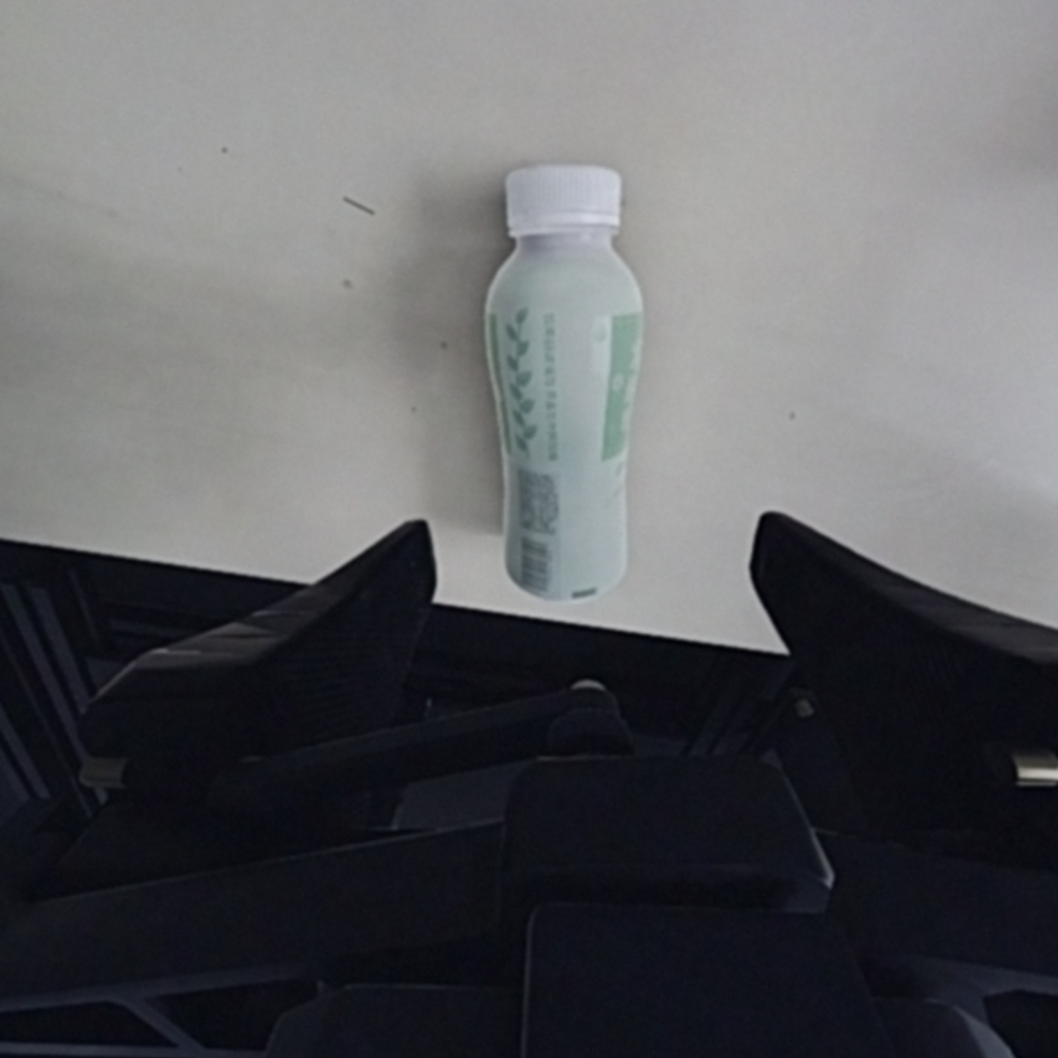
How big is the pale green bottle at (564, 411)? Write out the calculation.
Real size ~ 15.3 cm
Edges: (564, 210), (564, 602)
Size in the image = 602 - 210 = 392 px
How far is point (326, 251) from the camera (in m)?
0.186
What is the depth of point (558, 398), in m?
0.153
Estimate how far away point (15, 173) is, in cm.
17.4
